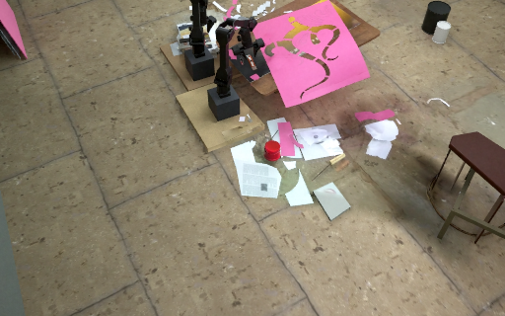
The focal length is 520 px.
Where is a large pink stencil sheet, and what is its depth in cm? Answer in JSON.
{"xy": [291, 87], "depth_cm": 286.5}
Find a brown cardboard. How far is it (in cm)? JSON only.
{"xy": [229, 133], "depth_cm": 289.5}
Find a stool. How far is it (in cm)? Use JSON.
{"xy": [467, 147], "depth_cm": 238.5}
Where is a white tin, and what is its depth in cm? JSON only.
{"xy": [443, 28], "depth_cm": 338.5}
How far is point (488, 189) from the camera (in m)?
2.71
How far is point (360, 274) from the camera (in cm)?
239.6
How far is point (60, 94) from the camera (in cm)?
314.9
